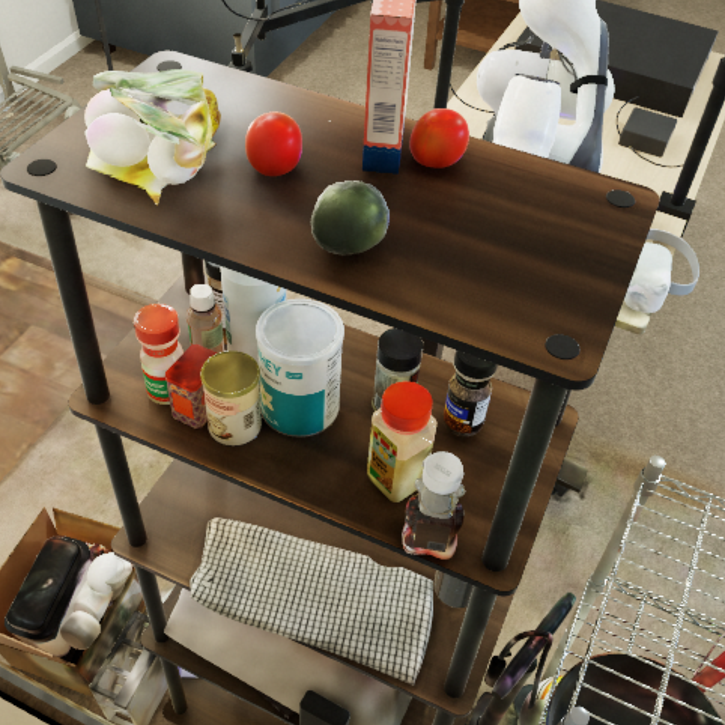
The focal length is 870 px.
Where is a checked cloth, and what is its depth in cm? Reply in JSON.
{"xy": [285, 597], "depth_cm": 130.2}
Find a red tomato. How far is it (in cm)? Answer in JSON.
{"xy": [436, 146], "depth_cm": 86.3}
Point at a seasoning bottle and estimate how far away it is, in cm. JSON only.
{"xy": [400, 448], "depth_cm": 94.8}
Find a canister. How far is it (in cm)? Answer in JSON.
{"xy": [294, 400], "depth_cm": 103.6}
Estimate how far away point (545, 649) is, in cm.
146.8
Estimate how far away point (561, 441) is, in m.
1.10
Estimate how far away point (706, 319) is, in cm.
275.2
